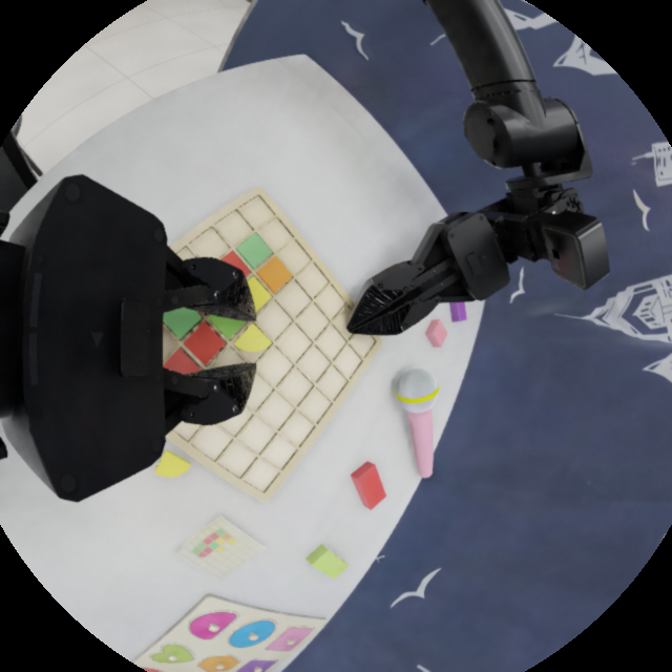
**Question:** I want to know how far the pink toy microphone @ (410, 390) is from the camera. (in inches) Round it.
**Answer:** 11 in

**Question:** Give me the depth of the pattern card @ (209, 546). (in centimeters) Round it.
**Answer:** 18 cm

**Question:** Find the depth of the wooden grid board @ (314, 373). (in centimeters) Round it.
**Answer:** 25 cm

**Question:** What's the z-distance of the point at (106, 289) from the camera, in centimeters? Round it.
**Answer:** 5 cm

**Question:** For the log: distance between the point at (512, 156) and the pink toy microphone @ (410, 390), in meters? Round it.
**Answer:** 0.27 m

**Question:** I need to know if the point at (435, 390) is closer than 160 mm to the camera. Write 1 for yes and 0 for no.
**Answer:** 0

